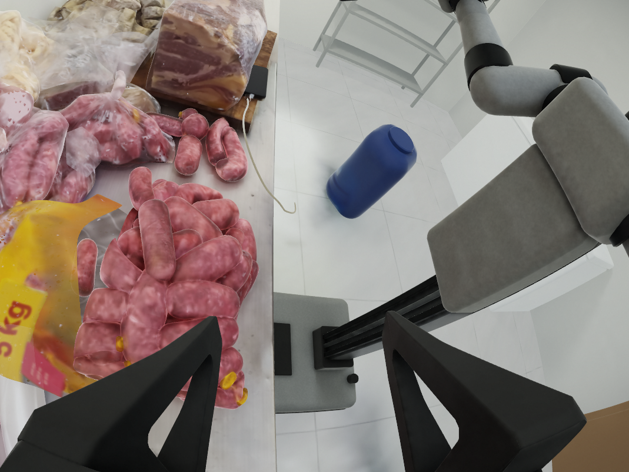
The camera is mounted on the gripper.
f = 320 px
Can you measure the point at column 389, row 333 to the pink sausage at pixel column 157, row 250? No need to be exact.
roughly 29 cm
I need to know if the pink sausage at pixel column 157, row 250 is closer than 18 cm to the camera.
no
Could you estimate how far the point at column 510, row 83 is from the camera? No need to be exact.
Somewhere near 36 cm.
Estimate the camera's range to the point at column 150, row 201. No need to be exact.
The camera is 35 cm from the point at column 150, row 201.
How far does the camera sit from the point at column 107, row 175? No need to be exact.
About 45 cm from the camera.
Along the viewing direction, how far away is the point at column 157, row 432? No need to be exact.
About 31 cm from the camera.
